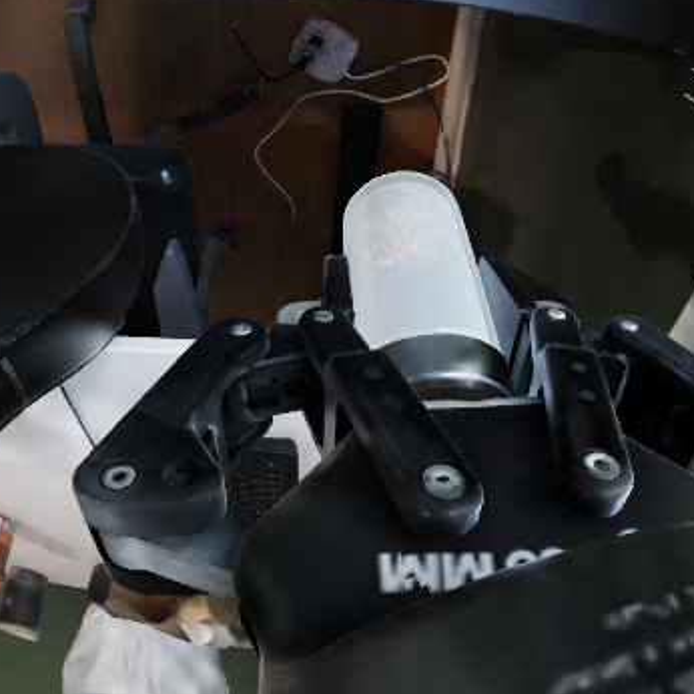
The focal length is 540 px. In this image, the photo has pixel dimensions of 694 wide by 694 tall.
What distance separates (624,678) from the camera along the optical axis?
0.096 ft

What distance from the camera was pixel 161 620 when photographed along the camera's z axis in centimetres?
55.4

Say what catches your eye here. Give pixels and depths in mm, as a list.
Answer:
- glass spice jar (390, 265): 145 mm
- white power strip (325, 51): 860 mm
- dark tin (11, 616): 791 mm

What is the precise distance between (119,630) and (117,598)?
1.246 feet

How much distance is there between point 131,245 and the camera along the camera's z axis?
0.429 metres

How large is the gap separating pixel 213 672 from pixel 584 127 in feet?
3.296

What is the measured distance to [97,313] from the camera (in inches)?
13.37

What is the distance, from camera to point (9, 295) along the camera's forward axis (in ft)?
0.974

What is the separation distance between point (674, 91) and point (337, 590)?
0.451m

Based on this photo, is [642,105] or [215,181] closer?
[642,105]

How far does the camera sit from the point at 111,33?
824mm

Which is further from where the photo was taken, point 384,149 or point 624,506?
point 384,149

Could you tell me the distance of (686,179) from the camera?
347 mm

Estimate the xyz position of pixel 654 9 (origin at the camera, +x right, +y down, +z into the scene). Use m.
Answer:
(0.216, -0.221, 0.272)

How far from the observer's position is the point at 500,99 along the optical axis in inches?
29.09

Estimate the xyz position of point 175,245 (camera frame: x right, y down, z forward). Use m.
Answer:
(-0.156, -0.090, 0.465)

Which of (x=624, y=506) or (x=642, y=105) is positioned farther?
(x=642, y=105)

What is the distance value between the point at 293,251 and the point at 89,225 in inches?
32.45
